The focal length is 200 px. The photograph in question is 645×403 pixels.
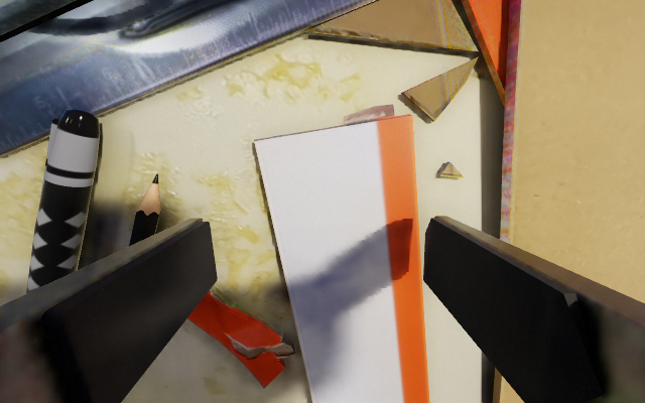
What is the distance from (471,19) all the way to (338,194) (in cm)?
7.3

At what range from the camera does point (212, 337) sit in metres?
0.093

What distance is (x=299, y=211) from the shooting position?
0.080 m

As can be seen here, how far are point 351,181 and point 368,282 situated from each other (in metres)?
0.045

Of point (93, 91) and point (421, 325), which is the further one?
point (421, 325)

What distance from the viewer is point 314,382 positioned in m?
0.099

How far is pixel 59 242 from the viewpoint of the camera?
73 mm

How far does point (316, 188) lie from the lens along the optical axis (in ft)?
0.258

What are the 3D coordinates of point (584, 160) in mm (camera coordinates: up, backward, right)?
(15, -73, 94)

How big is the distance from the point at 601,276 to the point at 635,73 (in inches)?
3.03

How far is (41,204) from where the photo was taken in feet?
0.226

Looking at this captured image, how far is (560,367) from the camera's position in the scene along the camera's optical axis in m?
0.033

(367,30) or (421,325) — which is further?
(421,325)

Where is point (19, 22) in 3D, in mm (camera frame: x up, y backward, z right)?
(56, -63, -95)

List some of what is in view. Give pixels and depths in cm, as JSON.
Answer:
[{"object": "torn orange card scrap", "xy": [243, 343], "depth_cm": 9.5}, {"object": "brown card wedge", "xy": [442, 91], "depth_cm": 7.3}, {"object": "white strip", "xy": [368, 218], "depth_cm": 8.2}, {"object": "orange card offcut", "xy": [492, 38], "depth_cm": 6.8}, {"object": "black pencil", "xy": [152, 196], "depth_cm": 7.6}]

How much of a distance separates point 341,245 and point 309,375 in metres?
0.068

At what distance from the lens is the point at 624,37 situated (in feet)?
0.208
